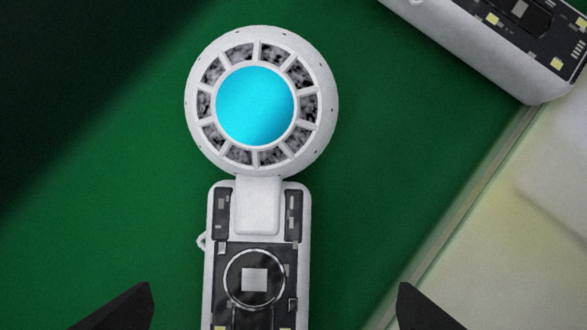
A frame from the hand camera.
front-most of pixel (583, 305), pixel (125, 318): pixel (125, 318)
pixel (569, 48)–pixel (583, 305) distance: 12 centimeters
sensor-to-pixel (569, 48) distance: 15 centimeters
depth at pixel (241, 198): 13 centimeters
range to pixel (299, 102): 12 centimeters
